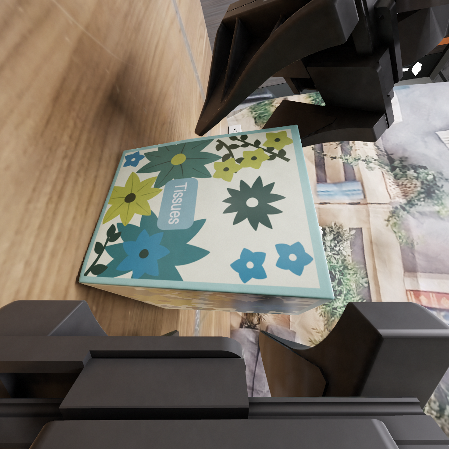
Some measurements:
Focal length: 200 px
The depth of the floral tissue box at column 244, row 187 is 4.5 in.
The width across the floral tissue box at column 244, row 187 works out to 5.1 in.
